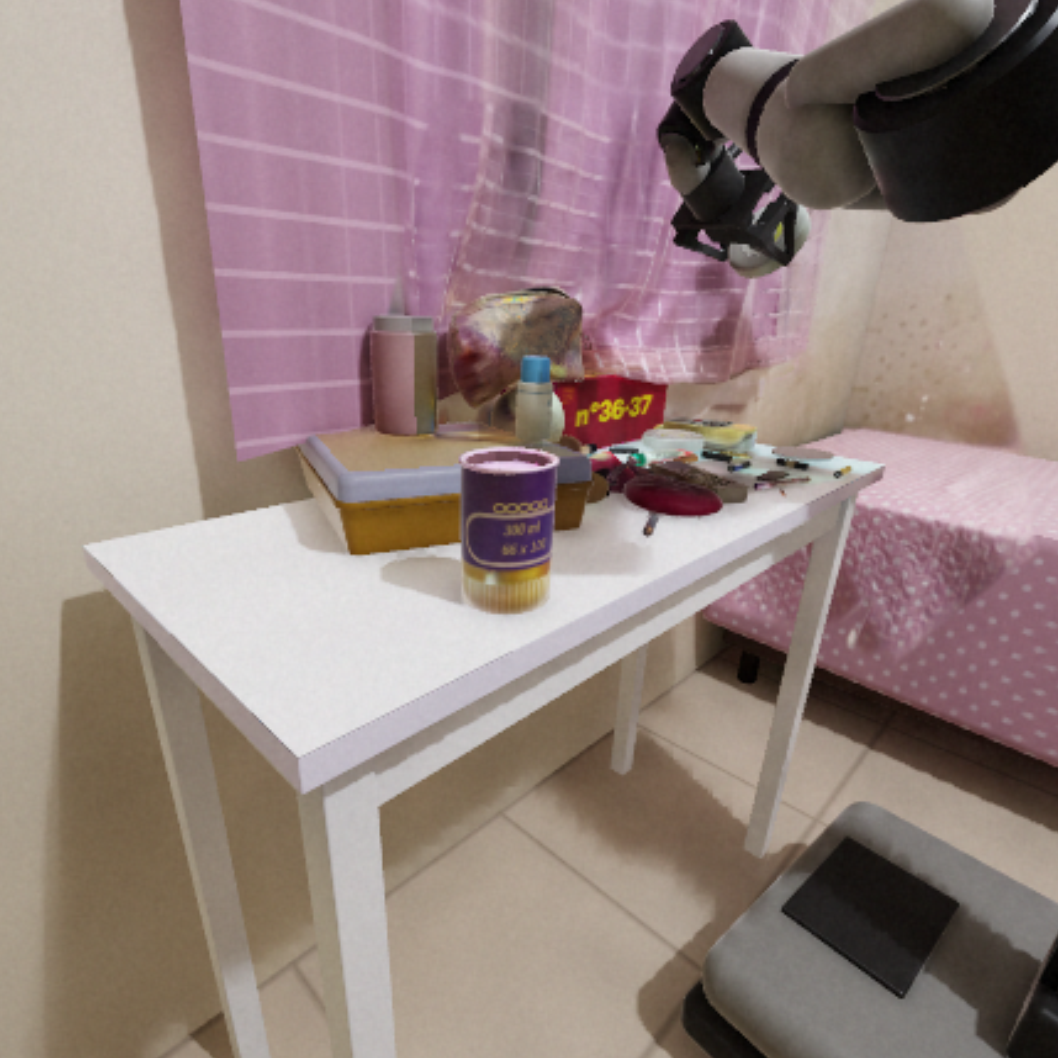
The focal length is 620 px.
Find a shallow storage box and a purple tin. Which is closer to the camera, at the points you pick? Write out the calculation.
Shallow storage box: pixel (358, 536), depth: about 51.8 cm
Purple tin: pixel (521, 536), depth: about 41.2 cm
Depths: 41.2 < 51.8
Closer: purple tin
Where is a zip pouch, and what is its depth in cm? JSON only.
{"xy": [499, 326], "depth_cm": 74.4}
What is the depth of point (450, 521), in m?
0.544
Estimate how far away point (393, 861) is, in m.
1.064
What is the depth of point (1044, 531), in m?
1.093
